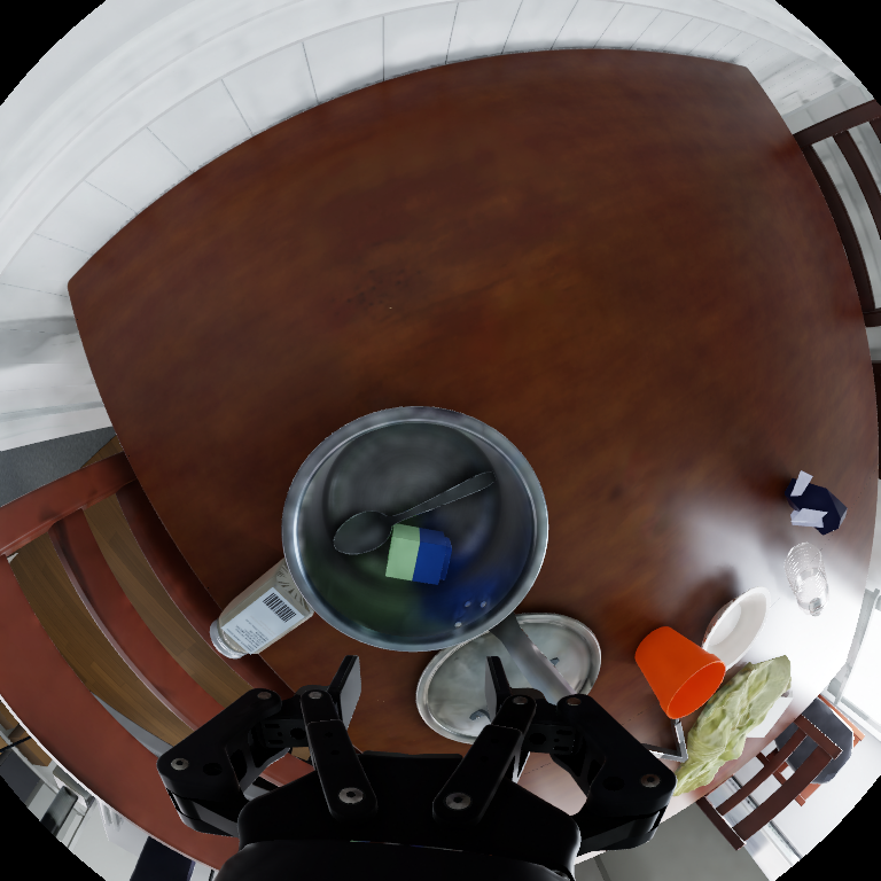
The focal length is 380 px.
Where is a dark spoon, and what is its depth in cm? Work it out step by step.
Position in the image: (361, 540)
Edge pixels: (335, 547), (483, 472)
Apparent size = √((483 − 335)² + (547 − 472)²) = 166 px
Physical size ≈ 12.4 cm
Distance from the camera = focal length × physical size / apparent size = 380 × 12.4 / 166 = 28.4 cm
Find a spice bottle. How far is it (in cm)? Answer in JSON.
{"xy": [254, 625], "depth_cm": 24.6}
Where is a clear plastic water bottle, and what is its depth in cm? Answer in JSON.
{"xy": [809, 563], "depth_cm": 31.9}
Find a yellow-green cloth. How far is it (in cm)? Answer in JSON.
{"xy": [735, 714], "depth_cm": 38.9}
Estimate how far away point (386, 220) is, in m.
0.255
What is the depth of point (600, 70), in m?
0.244
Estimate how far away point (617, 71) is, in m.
0.245
